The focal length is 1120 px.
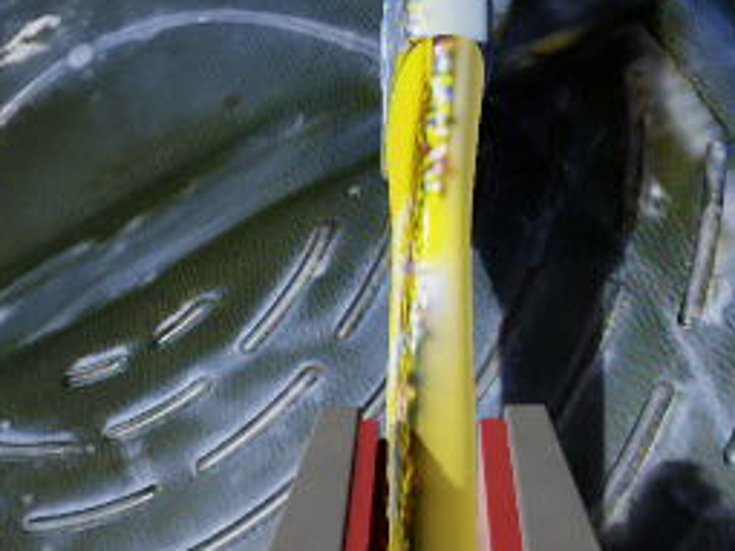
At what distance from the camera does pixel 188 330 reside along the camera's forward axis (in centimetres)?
20.3

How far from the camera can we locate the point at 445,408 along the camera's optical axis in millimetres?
133

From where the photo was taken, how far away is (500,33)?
0.729 feet

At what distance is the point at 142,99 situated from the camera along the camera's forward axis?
10.08 inches

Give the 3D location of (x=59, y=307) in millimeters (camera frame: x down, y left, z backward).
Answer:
(6, 60, -224)

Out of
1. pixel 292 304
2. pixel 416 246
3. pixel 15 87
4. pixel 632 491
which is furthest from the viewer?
pixel 15 87

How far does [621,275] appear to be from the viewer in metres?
0.176

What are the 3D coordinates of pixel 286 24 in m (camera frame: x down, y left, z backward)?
(-0.056, 0.018, -0.250)

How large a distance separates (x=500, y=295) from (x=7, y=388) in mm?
95

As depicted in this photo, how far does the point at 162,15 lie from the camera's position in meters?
0.263

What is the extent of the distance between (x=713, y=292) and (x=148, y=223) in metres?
0.120

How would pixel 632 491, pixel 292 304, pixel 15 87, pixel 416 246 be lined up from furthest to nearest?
pixel 15 87 > pixel 292 304 > pixel 632 491 > pixel 416 246

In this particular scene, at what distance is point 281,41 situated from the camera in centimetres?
24.9

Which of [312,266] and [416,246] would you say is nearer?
[416,246]

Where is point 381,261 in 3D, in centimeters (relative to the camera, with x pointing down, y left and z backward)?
(-0.3, -0.3, -19.3)

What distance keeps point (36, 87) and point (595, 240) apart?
0.149 m

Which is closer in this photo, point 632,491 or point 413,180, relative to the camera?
point 413,180

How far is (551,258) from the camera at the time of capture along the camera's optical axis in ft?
0.596

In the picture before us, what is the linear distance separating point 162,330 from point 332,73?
0.071 meters

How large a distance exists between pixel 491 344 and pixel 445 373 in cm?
4.6

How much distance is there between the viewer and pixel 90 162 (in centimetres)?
25.4
